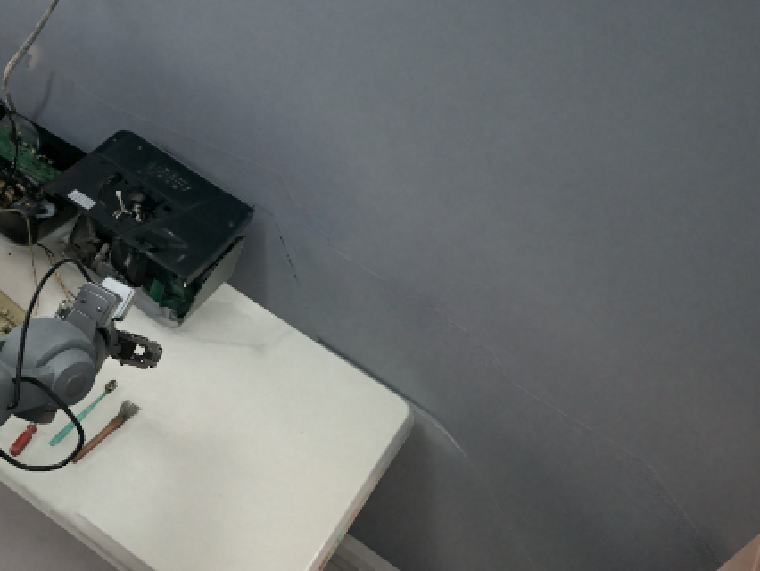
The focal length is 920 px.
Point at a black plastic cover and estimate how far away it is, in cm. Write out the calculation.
Position in the image: (177, 218)
Opposite edges: (80, 159), (224, 250)
Apparent span = √((224 - 80)² + (250 - 159)²) = 170 px
Actual span ≈ 30.7 cm
Distance = focal length · actual span / apparent span = 920 · 30.7 / 170 = 166.1 cm
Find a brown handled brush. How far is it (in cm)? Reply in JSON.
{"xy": [127, 407], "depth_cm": 148.0}
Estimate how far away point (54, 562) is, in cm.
181.9
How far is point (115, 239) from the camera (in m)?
1.63
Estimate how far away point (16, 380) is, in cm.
87.3
